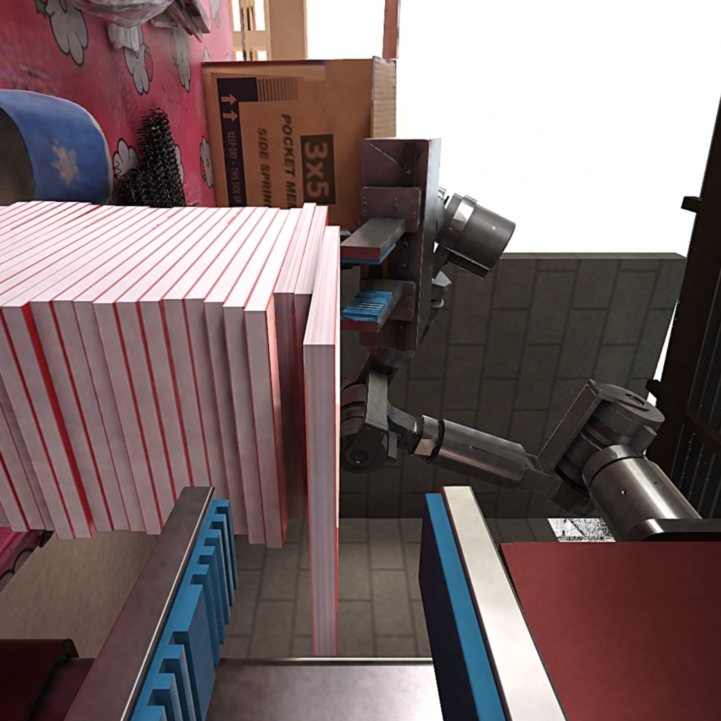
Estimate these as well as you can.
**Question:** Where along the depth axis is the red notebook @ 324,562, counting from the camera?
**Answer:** 4.4 inches

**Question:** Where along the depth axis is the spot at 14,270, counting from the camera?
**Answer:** 6.1 inches

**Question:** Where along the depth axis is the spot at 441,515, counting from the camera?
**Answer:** 3.6 inches

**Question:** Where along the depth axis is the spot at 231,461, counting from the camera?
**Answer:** 6.0 inches

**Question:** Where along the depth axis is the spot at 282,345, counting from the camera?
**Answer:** 5.6 inches

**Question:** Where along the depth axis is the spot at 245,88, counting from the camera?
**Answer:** 30.6 inches

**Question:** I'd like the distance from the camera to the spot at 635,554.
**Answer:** 15.7 inches

